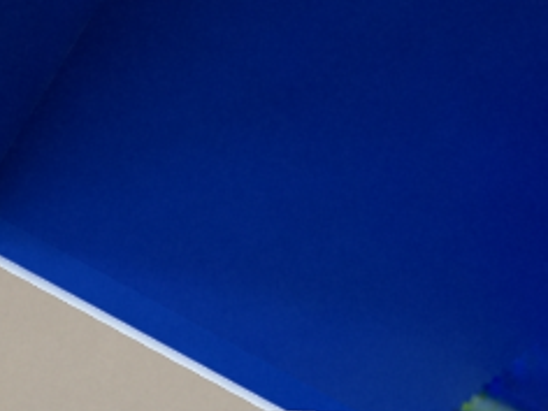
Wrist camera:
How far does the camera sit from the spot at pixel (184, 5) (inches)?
about 25.9 in
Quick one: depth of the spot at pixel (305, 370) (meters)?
about 0.626 m
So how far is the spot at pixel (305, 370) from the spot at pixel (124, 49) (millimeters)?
about 140 mm
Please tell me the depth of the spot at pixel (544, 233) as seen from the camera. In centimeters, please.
about 64.4 cm
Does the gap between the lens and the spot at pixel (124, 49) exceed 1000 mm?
nope
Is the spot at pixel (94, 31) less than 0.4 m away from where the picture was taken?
nope
